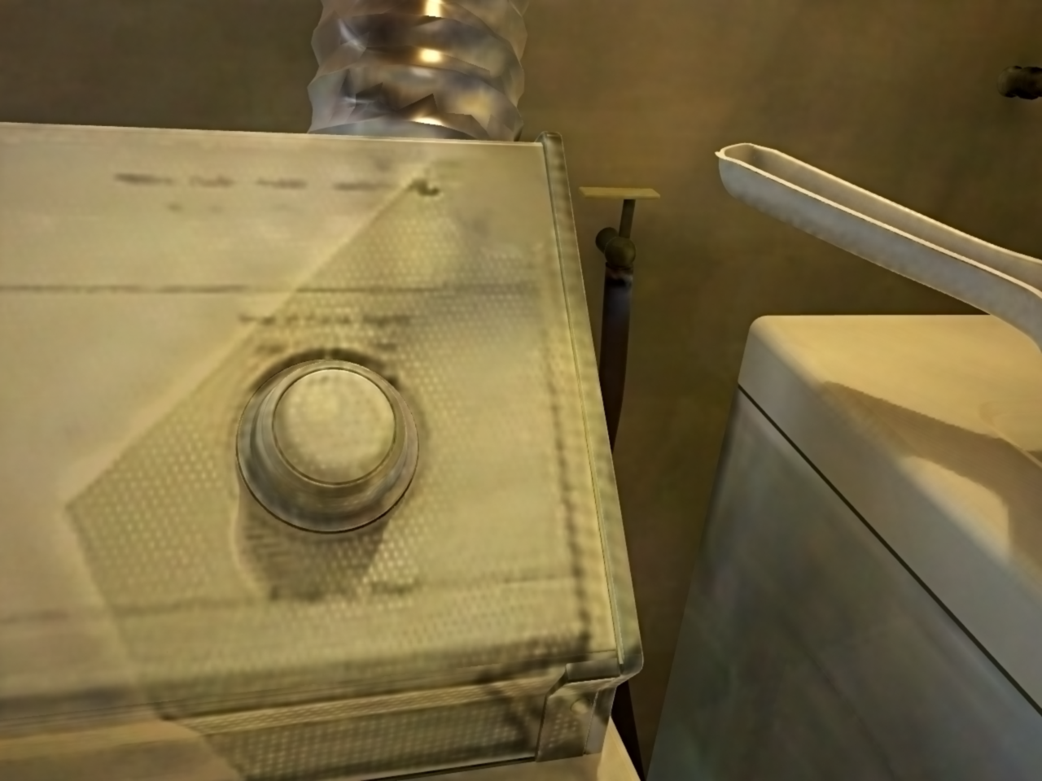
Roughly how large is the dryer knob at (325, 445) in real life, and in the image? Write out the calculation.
True size ~ 4.9 cm
Edge pixels: (237, 445), (417, 445)
Size in pixels = 417 - 237 = 180 px
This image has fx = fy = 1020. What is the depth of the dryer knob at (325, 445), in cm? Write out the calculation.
Depth = focal length * true size / size in pixels = 1020 * 4.9 / 180 = 27.8 cm
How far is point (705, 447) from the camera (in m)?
0.829
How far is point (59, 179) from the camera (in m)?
0.291
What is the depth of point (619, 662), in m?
0.288
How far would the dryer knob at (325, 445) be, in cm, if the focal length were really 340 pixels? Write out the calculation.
Depth = focal length * true size / size in pixels = 340 * 4.9 / 180 = 9.3 cm
